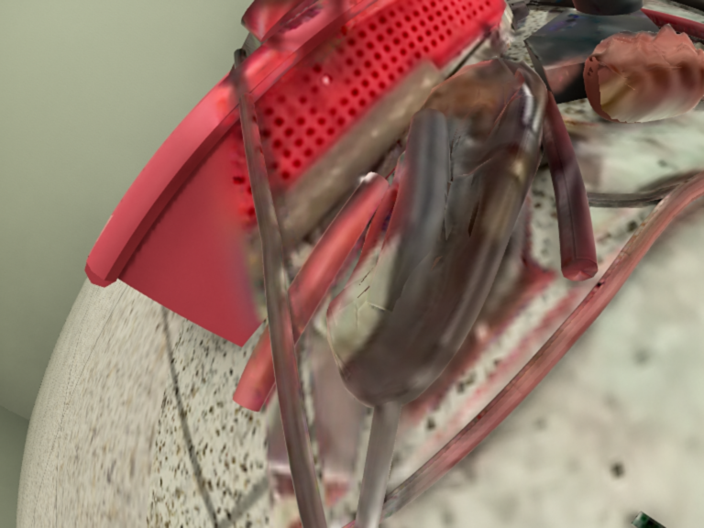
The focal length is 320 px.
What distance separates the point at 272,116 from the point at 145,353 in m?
0.207

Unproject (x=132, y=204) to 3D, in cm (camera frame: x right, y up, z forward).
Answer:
(-6.8, 1.8, 8.4)

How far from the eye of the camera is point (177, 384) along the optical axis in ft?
0.501

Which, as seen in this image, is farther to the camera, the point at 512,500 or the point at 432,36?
the point at 432,36

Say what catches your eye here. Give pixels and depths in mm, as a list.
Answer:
- pink hose [559,347]: 57 mm
- pinkish-brown jagged chunk [649,86]: 54 mm

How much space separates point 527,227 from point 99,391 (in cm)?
39.1

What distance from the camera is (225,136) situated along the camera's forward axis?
0.316ft

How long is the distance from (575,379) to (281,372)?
0.062m

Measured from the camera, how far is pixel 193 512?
95mm

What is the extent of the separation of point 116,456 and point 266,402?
17.3 centimetres

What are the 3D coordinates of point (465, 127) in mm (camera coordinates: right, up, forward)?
(33, 40, 86)

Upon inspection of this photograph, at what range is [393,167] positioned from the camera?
0.446 ft

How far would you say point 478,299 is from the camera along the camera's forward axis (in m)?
0.072

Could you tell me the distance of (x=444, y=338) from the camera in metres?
0.066

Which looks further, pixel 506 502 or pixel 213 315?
pixel 213 315

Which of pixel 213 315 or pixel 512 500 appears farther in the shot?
pixel 213 315

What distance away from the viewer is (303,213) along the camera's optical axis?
4.88 inches

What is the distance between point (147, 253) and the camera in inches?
3.83
